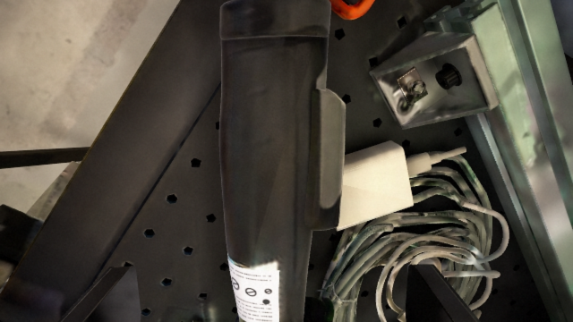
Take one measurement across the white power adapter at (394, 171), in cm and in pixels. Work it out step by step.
True size ≈ 4.0 cm
Edge pixels: (385, 142), (406, 207)
Size in the image = √((406 − 385)² + (207 − 142)²) = 68 px
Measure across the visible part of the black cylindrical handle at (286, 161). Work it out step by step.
True size ≈ 5.7 cm
Edge pixels: (220, 161), (344, 161)
Size in the image = 344 − 220 = 124 px
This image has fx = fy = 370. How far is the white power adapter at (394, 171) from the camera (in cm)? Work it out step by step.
Distance from the camera = focal length × true size / size in the image = 370 × 4.0 / 68 = 21.8 cm
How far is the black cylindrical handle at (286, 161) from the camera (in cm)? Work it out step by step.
Distance from the camera = focal length × true size / size in the image = 370 × 5.7 / 124 = 17.0 cm
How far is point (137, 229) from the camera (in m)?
0.211
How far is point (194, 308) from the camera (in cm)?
23.9
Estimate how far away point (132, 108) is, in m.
0.200
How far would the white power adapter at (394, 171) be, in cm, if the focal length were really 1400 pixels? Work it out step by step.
Distance from the camera = focal length × true size / size in the image = 1400 × 4.0 / 68 = 82.4 cm
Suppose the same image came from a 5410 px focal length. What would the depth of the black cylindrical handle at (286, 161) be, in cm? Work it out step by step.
Distance from the camera = focal length × true size / size in the image = 5410 × 5.7 / 124 = 248.7 cm
